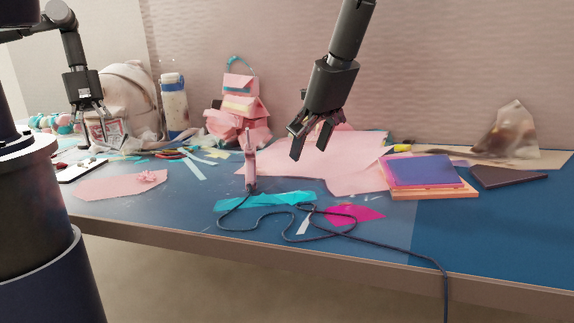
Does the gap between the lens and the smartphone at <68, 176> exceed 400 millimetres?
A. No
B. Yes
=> B. Yes
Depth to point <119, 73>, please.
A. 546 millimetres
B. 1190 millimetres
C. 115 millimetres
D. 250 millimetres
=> B. 1190 millimetres
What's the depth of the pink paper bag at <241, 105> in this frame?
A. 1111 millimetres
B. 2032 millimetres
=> A. 1111 millimetres
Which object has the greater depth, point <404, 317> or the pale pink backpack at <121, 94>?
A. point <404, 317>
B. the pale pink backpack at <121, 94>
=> A. point <404, 317>
